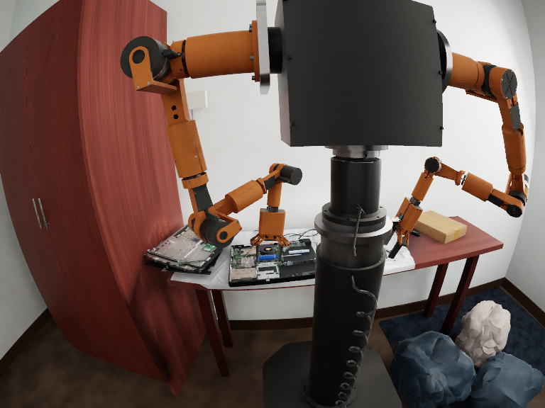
> What is the depth value of the flat black panel at (x=171, y=267)?
(A) 88.2 cm (B) 42.4 cm
A
> Determine whether point (x=246, y=176) is located at a distance greater than 290 cm from the camera.
(A) Yes (B) No
B
> What's the spatial distance between the silver hard drive caddy at (x=262, y=271) and the cardboard box at (x=443, y=229)?
(A) 55.6 cm (B) 83.5 cm
B
> depth of the silver hard drive caddy at (x=262, y=271)
(A) 136.0 cm (B) 85.0 cm
B
> Find the depth of the cardboard box at (x=443, y=229).
(A) 167.4 cm (B) 56.6 cm (C) 97.4 cm (D) 32.9 cm
C
> Can you see whether point (x=64, y=229) or point (x=240, y=401) is farther from the camera?
(A) point (x=64, y=229) (B) point (x=240, y=401)
B
